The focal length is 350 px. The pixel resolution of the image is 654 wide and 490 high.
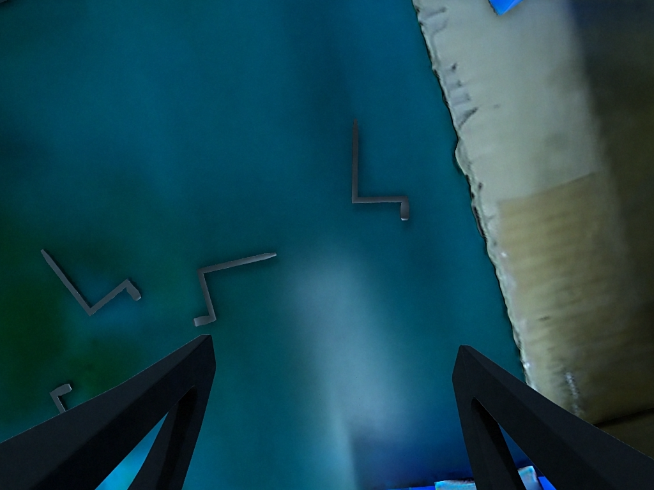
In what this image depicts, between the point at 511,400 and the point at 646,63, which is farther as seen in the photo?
the point at 646,63

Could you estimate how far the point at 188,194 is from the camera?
184 mm

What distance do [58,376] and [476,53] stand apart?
0.911 ft

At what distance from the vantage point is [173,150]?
0.183 metres

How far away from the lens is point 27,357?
19.1 cm

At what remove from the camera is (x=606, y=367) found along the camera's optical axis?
0.183 meters

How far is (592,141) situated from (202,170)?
0.652ft

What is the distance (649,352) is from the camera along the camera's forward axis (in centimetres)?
18.2

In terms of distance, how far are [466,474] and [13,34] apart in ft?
1.093

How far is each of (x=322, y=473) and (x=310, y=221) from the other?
0.138 meters

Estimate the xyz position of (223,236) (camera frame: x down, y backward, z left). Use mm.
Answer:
(-5, -186, 55)

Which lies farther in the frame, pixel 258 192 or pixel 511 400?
pixel 258 192

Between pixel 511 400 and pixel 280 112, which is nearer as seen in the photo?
pixel 511 400

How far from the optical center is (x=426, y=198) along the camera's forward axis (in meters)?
0.183

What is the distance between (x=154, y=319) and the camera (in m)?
0.189

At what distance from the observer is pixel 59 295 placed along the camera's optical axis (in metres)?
0.189

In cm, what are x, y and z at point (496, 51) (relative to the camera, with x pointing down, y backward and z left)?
(-9.6, -17.4, -8.4)
